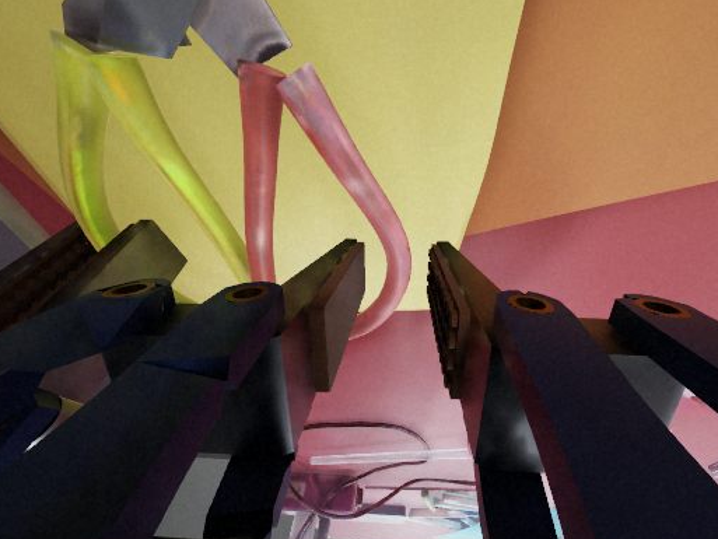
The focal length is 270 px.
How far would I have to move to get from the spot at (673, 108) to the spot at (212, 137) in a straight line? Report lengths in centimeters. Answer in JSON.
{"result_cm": 13.8}

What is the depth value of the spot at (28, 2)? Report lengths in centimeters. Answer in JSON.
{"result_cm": 7.2}

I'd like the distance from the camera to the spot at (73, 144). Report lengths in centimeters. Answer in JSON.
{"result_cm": 8.1}

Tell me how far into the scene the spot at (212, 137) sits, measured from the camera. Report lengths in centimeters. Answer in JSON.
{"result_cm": 8.7}

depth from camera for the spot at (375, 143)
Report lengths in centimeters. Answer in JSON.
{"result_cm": 7.9}

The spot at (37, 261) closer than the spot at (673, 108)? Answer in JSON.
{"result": false}

